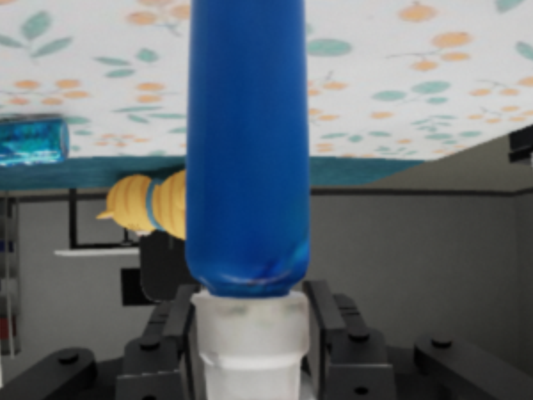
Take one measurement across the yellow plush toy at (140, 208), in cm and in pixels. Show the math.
Actual size ≈ 8.7 cm
Opposite edges: (140, 236), (141, 176)
Size in the image = √((141 − 140)² + (236 − 176)²) = 60 px
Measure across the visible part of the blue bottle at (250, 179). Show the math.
Actual size ≈ 3.4 cm
Opposite edges: (185, 179), (309, 179)
Size in the image = 309 − 185 = 124 px
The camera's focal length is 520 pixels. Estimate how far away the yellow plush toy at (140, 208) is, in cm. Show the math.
Depth = focal length × actual size ÷ size in the image = 520 × 8.7 ÷ 60 = 75.4 cm
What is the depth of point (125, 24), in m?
0.27
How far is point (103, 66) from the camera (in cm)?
32.8
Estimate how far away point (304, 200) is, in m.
0.14
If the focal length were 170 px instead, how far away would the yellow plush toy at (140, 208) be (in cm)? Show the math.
Depth = focal length × actual size ÷ size in the image = 170 × 8.7 ÷ 60 = 24.6 cm
